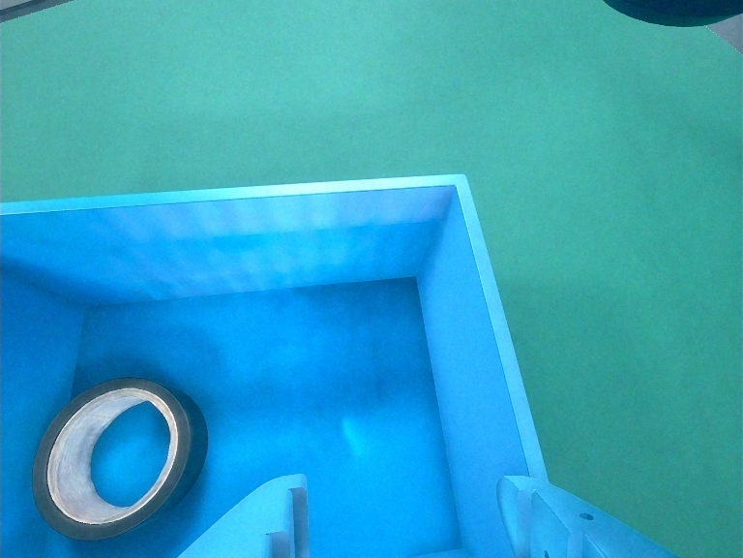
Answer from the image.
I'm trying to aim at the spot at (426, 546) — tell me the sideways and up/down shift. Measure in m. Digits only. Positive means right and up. 0.014, -0.070
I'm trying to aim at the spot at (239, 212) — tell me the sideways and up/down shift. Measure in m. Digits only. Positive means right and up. -0.048, 0.053
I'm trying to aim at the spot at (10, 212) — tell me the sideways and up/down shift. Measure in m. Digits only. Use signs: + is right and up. -0.107, 0.051
